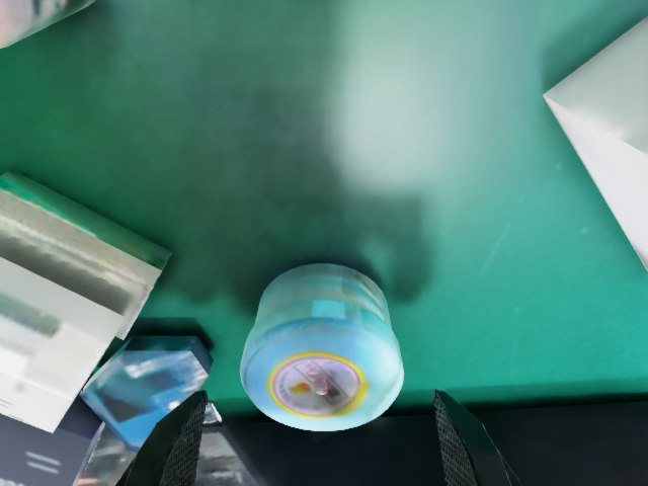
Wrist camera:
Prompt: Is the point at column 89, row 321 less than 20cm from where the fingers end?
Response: Yep

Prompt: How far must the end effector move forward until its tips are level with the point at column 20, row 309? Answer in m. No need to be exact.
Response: 0.01

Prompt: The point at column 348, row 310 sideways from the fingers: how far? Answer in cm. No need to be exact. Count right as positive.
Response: 1

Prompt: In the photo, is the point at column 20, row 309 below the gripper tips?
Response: Nope

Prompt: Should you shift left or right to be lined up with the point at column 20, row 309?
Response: left

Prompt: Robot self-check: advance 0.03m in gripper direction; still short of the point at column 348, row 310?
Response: Nope

